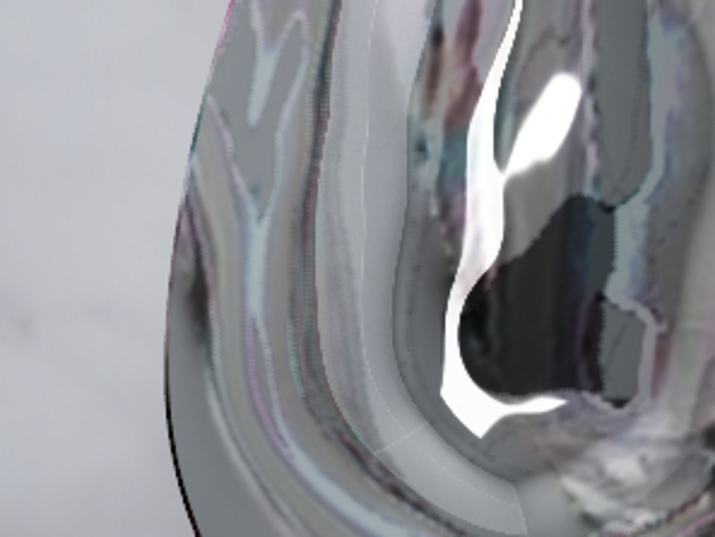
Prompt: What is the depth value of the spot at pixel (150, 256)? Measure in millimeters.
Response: Its depth is about 399 millimeters.

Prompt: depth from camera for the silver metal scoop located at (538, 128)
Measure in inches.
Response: The silver metal scoop located at (538, 128) sits about 7.3 inches away.

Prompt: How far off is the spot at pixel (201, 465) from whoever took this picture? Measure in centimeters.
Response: It's 14.5 centimeters away.

